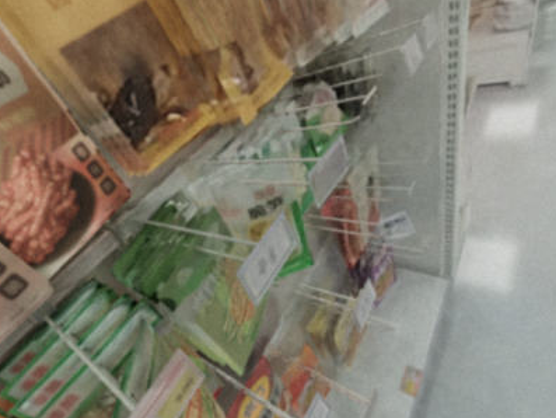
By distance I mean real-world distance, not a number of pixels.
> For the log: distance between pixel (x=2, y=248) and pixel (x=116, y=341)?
6 in
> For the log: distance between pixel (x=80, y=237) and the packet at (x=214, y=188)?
8 in
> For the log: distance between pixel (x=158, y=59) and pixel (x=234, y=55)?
4 in
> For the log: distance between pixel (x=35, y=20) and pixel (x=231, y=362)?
19 in
